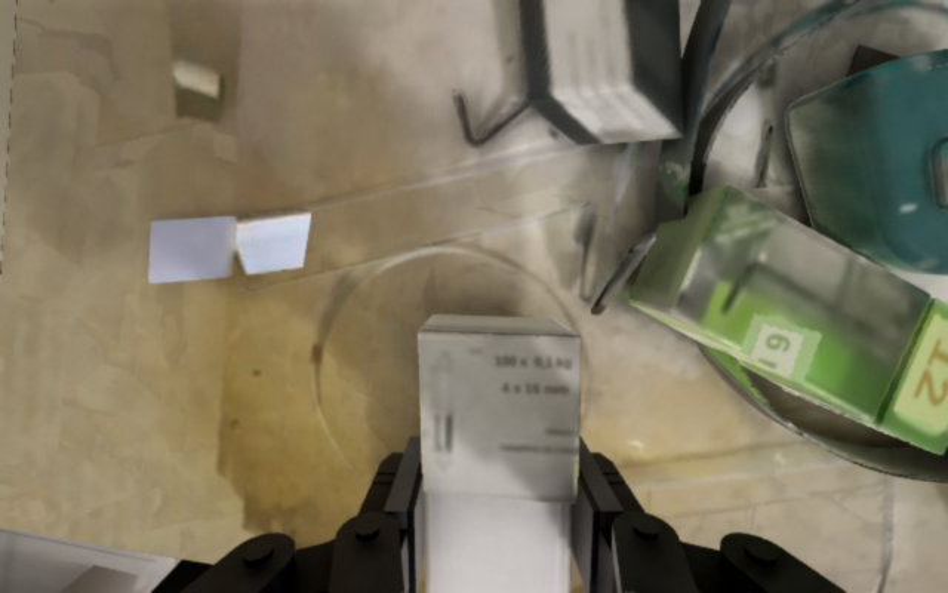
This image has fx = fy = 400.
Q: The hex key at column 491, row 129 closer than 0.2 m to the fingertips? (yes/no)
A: Yes.
